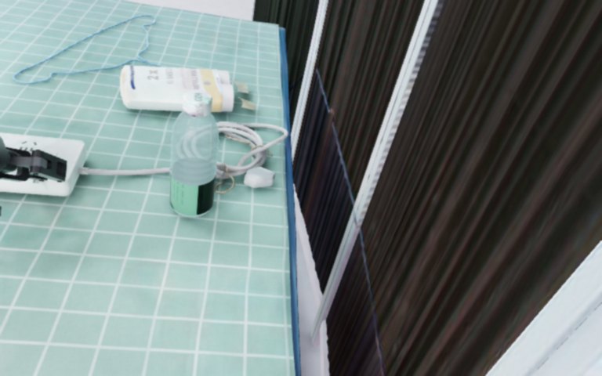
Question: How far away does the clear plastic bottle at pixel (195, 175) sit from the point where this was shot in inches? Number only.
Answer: 23.1

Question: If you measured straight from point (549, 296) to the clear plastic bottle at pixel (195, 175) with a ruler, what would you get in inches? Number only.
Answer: 15.7

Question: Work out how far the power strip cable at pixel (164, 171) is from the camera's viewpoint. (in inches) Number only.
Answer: 26.9

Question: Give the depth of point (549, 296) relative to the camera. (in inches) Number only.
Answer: 14.4

